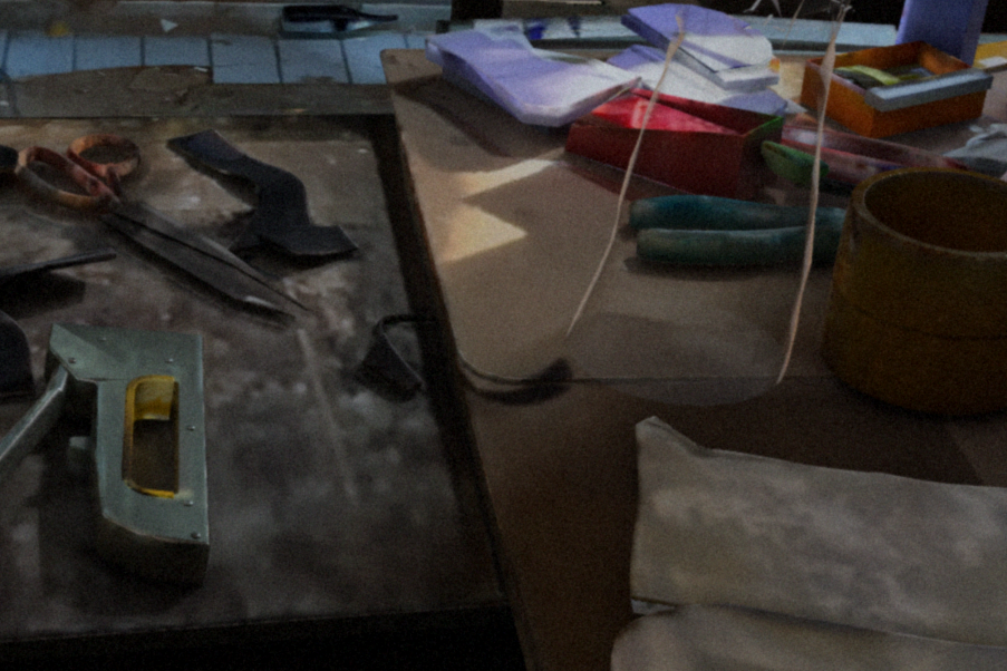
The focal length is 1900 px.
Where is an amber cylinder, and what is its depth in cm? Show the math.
Position in the image: (950, 329)
Endpoints: (925, 167), (925, 412)
Span in the image = 412 - 167 = 245 px
Actual span ~ 11.4 cm
Depth = focal length * actual span / span in the image = 1900 * 11.4 / 245 = 88.4 cm
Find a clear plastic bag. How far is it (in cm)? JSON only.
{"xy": [718, 330], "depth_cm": 83.6}
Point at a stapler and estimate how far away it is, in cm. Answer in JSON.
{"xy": [100, 365], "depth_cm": 82.8}
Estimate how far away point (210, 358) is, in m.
0.882
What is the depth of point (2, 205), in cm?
100.2
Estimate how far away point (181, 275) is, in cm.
94.7
